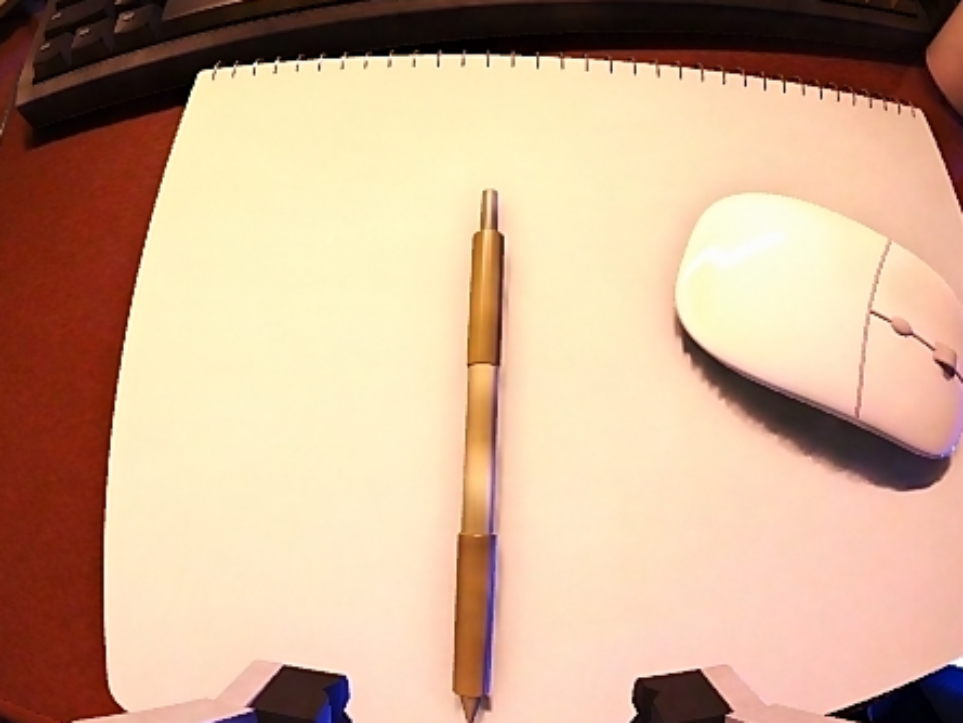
The pen at [477, 503] - up or down from the tool axis in the wrist image? Tell me briefly. Camera frame says up.
How far across, left or right, is the white computer mouse at [832, 340] from the jaws? Tell me briefly. About 0.089 m to the right.
How far would my fingertips travel in a straight line to get to the spot at [752, 650]? Tell me briefly. Something like 0.088 m.
